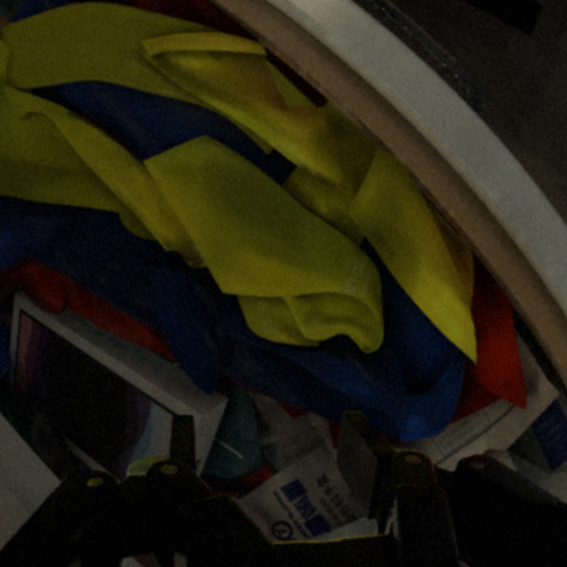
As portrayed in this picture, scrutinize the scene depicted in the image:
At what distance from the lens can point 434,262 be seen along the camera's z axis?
23.2 centimetres

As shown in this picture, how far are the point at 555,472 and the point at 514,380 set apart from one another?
9.1cm

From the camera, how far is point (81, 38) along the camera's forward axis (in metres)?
0.235

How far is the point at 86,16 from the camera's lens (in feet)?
0.761

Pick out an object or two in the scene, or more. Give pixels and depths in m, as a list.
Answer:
- yellow crumpled sheet (233,231): 0.243 m

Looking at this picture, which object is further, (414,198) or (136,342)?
(136,342)

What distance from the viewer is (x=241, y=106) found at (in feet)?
0.759

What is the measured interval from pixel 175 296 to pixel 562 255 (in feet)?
0.634

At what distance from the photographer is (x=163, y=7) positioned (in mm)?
240

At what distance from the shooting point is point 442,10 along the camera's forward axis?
2.930 ft

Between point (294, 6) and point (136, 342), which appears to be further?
point (136, 342)

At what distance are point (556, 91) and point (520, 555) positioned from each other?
104.0 cm

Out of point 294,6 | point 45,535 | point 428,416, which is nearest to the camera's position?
point 45,535

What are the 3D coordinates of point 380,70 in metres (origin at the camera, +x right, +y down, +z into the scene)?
(0.042, -0.085, 0.185)

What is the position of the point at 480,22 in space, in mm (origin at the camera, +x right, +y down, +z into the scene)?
(431, -537, 881)

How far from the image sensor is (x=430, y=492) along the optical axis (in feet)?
0.332

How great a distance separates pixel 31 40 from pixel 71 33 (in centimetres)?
2.9

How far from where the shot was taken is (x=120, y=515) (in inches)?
3.97
